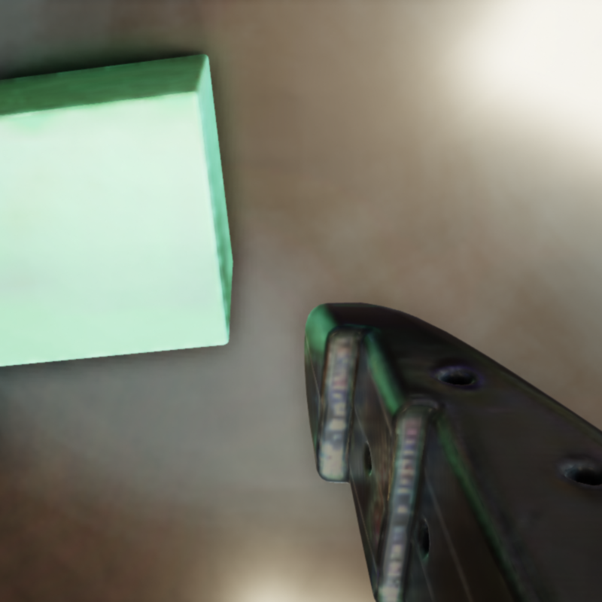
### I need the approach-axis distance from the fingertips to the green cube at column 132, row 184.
1.1 centimetres

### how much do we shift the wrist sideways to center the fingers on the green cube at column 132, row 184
0.1 centimetres right

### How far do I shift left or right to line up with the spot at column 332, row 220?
1.9 centimetres right

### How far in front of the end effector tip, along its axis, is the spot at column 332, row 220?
2.9 centimetres

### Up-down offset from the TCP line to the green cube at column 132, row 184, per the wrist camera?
0.7 centimetres up

